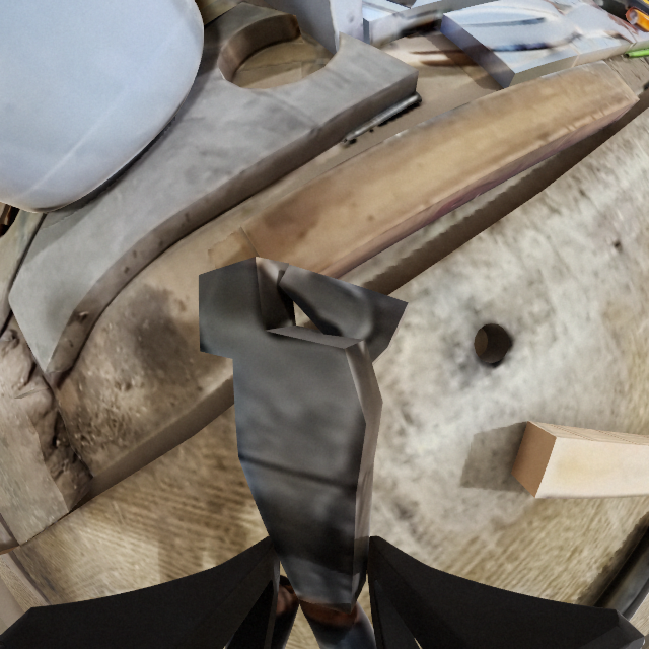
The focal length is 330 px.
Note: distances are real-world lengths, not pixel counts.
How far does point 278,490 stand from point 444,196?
4.83 inches

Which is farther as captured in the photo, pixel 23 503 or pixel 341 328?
pixel 23 503

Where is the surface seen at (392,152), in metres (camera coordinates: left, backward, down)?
(-0.030, -0.128, -0.076)

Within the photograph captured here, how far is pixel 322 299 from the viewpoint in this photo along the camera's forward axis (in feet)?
0.24

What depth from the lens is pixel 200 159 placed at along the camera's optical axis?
14.7 cm

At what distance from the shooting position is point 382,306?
0.247 feet

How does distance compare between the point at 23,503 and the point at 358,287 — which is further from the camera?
the point at 23,503

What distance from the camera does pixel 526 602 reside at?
0.03 meters

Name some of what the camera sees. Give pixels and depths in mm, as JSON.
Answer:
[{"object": "pale wooden stick", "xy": [614, 456], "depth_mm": 92}, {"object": "grey board", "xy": [222, 138], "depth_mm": 145}]

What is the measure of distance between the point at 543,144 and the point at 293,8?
0.618ft

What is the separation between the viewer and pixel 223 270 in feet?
0.23

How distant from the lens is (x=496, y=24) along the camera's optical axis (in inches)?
5.25

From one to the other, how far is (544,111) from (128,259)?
0.24m

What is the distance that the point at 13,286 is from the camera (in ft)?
0.55

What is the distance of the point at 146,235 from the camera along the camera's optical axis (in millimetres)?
151

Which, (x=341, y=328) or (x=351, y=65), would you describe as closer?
(x=341, y=328)

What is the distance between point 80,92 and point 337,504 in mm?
173

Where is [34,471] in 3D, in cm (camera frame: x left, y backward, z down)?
(22.2, -16.3, 11.2)
